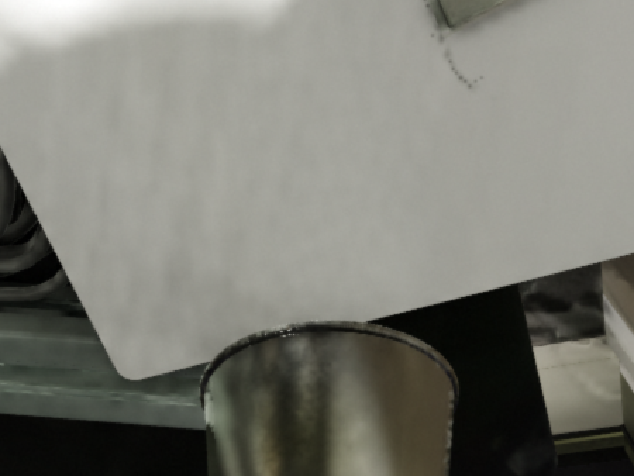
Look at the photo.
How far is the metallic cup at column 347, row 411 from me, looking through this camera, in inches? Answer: Around 5.1 in
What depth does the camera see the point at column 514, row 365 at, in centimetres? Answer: Around 25.7 cm
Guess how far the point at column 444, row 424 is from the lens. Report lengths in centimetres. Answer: Around 14.4 cm
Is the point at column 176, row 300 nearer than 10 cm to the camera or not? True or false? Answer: False
